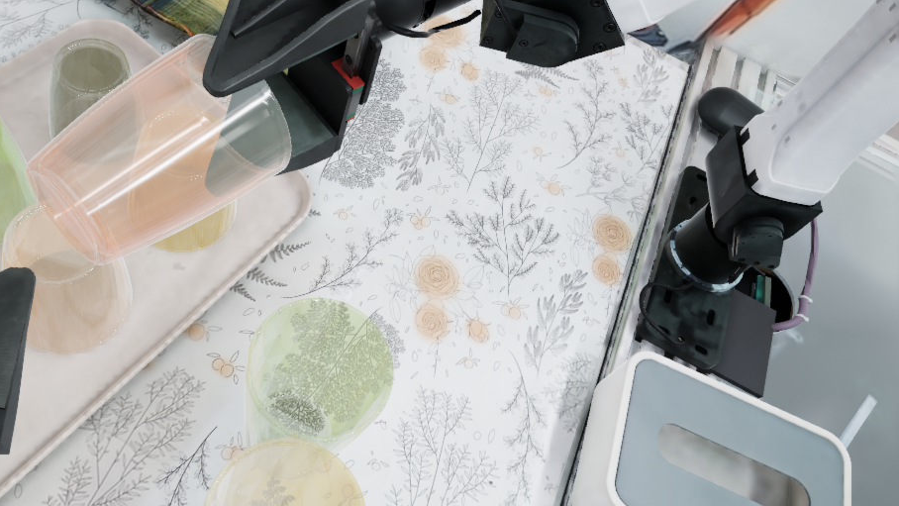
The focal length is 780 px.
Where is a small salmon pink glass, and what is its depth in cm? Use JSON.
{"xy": [103, 171], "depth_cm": 31.9}
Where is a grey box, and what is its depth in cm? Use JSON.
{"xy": [596, 472], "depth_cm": 54.9}
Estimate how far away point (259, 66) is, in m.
0.342
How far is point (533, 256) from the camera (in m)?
0.687
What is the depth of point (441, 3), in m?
0.453
